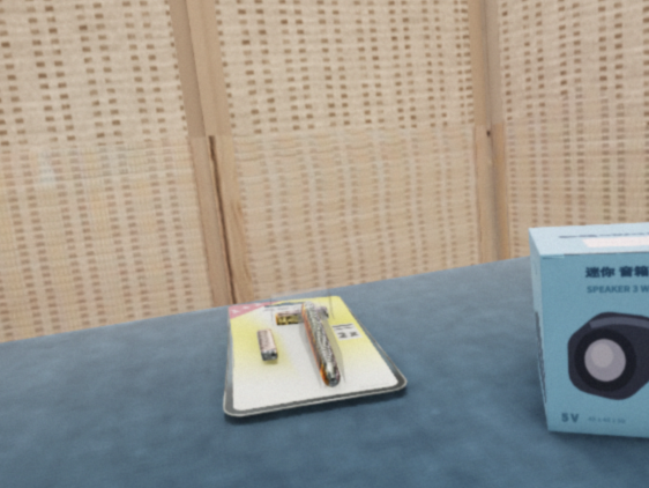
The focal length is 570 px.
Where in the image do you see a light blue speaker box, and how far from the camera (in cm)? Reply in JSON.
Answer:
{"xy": [621, 316], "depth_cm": 24.4}

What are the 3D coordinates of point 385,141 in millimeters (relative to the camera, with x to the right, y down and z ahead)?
(102, -173, 952)

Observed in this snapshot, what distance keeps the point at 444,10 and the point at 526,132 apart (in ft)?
0.829

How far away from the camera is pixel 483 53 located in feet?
3.303

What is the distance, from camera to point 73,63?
0.773 meters

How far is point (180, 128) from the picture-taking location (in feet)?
2.687

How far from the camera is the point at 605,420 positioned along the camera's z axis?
25.5 centimetres

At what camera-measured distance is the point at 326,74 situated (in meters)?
0.892

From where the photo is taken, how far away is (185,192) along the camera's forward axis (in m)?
0.836

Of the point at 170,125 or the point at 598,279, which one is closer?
the point at 598,279

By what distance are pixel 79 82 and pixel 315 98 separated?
0.346 meters

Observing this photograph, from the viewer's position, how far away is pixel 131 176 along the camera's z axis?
815 mm

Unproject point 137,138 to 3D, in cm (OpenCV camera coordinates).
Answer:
(-26.9, -15.2, 80.8)

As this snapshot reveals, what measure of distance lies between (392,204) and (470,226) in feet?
0.580

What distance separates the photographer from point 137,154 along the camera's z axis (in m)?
0.812

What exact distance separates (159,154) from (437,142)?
0.475m

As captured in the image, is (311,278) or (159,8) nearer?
(159,8)

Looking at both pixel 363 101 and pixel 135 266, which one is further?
pixel 363 101
